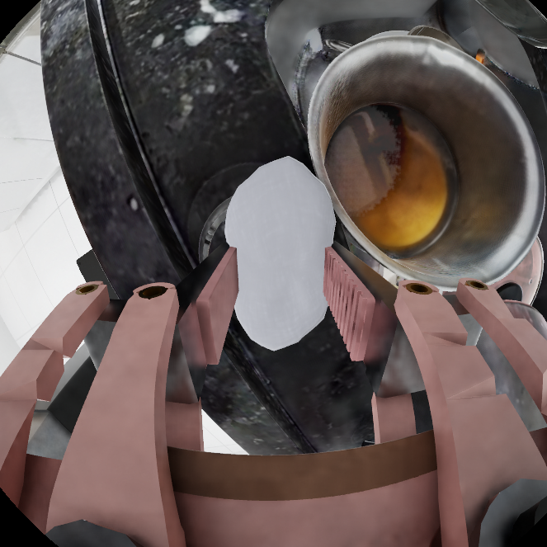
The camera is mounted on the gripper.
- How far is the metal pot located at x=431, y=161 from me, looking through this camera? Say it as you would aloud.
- one hundred seventy-four millimetres
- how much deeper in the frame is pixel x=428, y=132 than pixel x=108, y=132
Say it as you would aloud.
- sixty-four millimetres
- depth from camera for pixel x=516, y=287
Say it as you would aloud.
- one hundred eighty-three millimetres
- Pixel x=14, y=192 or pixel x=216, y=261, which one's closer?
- pixel x=216, y=261
